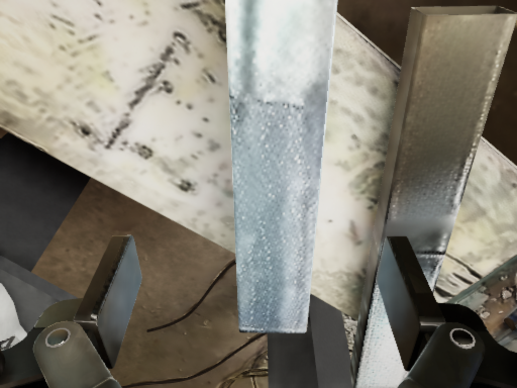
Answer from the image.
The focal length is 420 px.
Give me the depth of point <245, 109>. I need it in cm. Reply in plain English.

The estimated depth of point <245, 109> from the camera is 22.7 cm.

How far is point <479, 46> from the end of the gripper fingers? I need it in cm. Reply in plain English.

The distance separating point <479, 46> from the fingertips is 17.1 cm.

Along the gripper's pointing direction, how far is the fingertip plane from point <9, 330>? I need it in cm. Reply in plain English.

Along where the gripper points, the separation between its tips and point <9, 330> is 11.9 cm.

Relative to the hand, does point <9, 330> fall on the left or right? Reply in plain English.

Point <9, 330> lies to the gripper's left.

